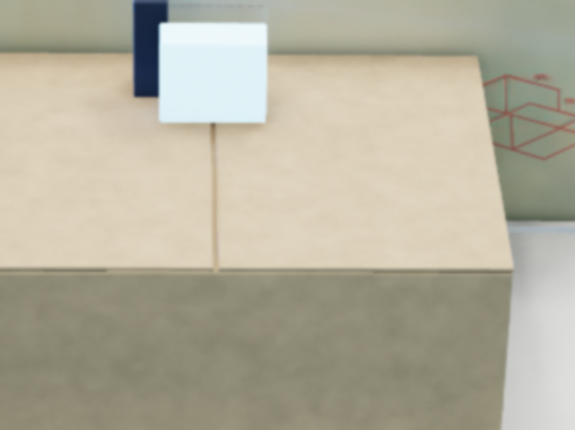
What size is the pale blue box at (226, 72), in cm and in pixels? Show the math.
True size ≈ 9.5 cm
Edge pixels: (160, 72), (266, 72)
Size in the image = 266 − 160 = 106 px
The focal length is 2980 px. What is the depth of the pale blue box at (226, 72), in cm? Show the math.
Distance = focal length × true size / size in the image = 2980 × 9.5 / 106 = 267.1 cm
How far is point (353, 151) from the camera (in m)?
2.655
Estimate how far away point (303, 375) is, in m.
2.550
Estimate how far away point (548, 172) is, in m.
2.910
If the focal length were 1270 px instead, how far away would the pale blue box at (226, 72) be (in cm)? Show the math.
Distance = focal length × true size / size in the image = 1270 × 9.5 / 106 = 113.8 cm
